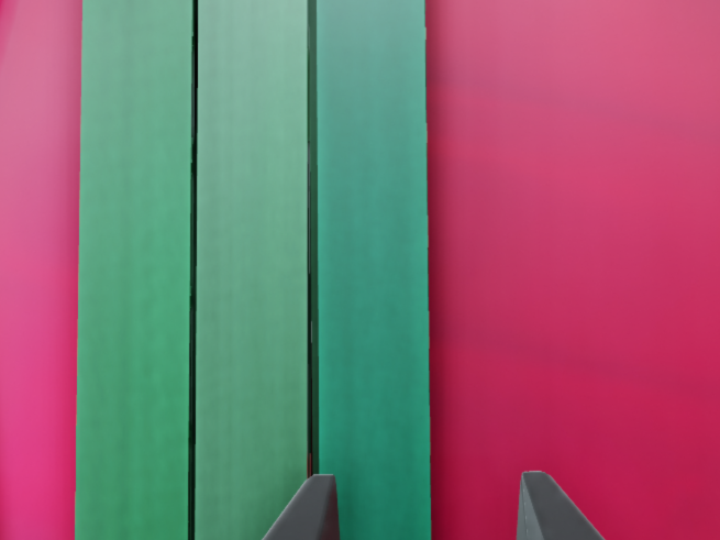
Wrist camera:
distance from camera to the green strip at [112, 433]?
Approximately 5.1 inches.
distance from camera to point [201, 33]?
Approximately 5.2 inches.
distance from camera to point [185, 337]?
Approximately 5.1 inches.
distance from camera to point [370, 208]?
Approximately 5.1 inches.
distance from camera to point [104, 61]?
Approximately 5.2 inches.
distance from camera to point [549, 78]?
Approximately 5.6 inches.
